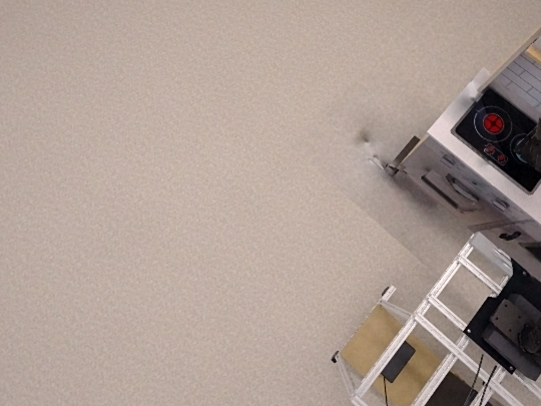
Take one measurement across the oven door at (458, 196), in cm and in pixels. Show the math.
Physical span ≈ 33.1 cm
Opposite edges: (409, 155), (489, 221)
Apparent span = √((489 − 409)² + (221 − 155)²) = 104 px
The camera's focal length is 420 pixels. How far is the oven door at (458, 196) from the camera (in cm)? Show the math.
Distance from the camera = focal length × physical span / apparent span = 420 × 33.1 / 104 = 133.7 cm
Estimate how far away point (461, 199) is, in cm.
144.4
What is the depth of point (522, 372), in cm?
104.4
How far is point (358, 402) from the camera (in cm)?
104.8
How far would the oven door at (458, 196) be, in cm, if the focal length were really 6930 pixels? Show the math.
Distance from the camera = focal length × physical span / apparent span = 6930 × 33.1 / 104 = 2205.6 cm
